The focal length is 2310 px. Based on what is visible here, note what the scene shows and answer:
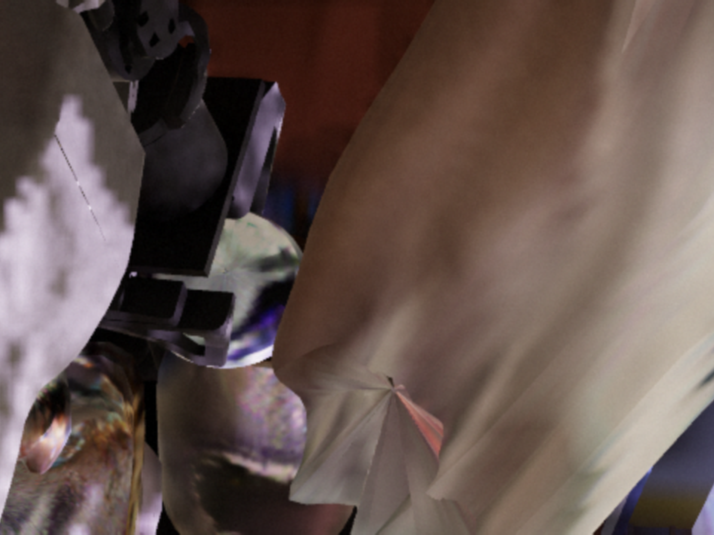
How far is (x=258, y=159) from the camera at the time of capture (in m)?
1.048

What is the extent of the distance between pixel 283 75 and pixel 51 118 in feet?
1.453

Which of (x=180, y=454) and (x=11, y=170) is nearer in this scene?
(x=11, y=170)

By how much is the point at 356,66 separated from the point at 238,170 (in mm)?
248

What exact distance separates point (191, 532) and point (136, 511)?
0.139m

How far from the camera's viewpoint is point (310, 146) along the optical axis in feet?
4.366

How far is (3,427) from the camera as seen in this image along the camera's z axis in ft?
2.634

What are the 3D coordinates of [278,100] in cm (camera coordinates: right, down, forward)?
(-3.6, -7.7, 106.6)

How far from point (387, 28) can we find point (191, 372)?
0.210 metres

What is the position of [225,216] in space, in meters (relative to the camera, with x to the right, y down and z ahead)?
(-0.058, -0.023, 1.012)

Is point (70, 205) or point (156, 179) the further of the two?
point (156, 179)

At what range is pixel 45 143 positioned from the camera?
0.826 metres

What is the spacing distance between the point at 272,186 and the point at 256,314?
0.290 m

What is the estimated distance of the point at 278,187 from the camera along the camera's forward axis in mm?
1373

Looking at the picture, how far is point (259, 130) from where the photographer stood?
105.1 cm

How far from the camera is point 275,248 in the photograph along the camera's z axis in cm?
110.9

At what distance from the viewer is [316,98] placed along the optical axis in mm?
1286

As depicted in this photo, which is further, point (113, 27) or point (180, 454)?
point (180, 454)

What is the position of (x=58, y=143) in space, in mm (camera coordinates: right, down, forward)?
(-108, -45, 833)

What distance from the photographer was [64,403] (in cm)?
122.9

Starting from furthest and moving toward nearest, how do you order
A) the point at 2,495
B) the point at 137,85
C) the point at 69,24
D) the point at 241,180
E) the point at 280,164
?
the point at 280,164
the point at 241,180
the point at 137,85
the point at 69,24
the point at 2,495

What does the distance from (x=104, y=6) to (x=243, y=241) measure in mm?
242

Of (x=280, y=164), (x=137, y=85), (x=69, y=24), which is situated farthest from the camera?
(x=280, y=164)
